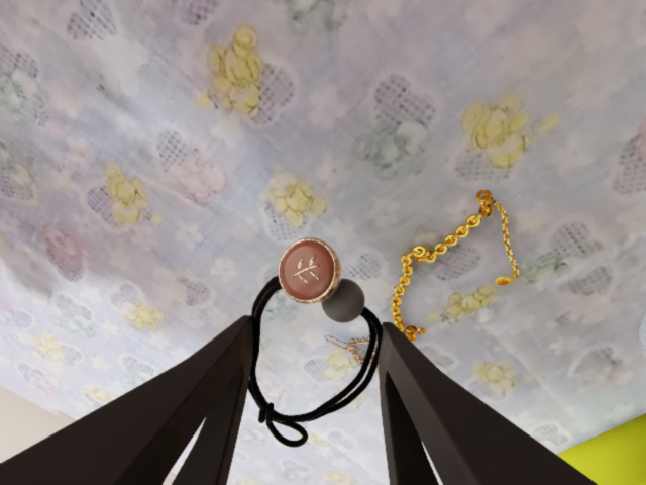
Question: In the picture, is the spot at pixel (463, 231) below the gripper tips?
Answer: No.

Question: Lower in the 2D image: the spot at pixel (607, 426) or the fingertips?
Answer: In the 2D image, the spot at pixel (607, 426) appears lower than the fingertips.

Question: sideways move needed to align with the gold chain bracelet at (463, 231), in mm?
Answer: Something like 65 mm to the right.

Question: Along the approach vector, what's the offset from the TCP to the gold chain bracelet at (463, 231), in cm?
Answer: 6.2 cm along the approach axis.

